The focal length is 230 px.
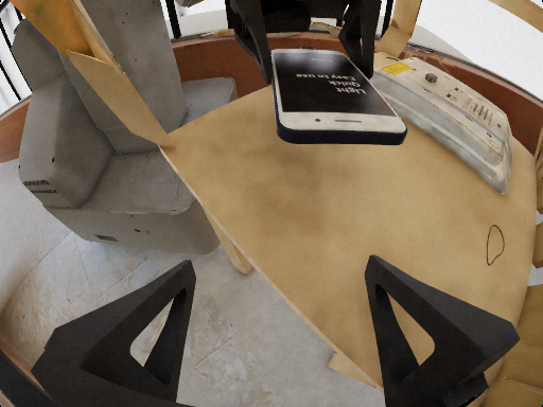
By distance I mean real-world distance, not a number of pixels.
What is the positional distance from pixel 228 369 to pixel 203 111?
625mm

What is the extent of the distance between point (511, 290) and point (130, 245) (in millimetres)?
711

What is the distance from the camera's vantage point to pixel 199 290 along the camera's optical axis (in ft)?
1.78

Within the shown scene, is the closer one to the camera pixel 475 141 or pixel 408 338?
pixel 408 338

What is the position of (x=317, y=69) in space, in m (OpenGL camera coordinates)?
(0.035, 0.102, -0.154)

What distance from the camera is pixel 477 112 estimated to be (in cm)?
20.3

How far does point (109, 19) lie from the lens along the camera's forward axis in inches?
8.38

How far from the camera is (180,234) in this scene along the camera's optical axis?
0.44 m

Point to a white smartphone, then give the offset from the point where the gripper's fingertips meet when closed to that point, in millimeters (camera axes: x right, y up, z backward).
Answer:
(332, 98), offset (32, 95, -14)

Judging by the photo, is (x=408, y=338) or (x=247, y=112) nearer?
(x=408, y=338)

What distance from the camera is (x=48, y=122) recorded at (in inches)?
12.18

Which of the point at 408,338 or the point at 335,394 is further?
the point at 335,394

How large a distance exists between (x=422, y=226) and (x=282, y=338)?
1.439 ft

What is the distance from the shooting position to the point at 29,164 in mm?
313

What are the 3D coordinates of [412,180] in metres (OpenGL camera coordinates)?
(0.129, 0.021, -0.186)

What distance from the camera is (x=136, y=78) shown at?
318 millimetres

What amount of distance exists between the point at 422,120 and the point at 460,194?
0.322ft

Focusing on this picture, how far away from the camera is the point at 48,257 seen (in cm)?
58.2
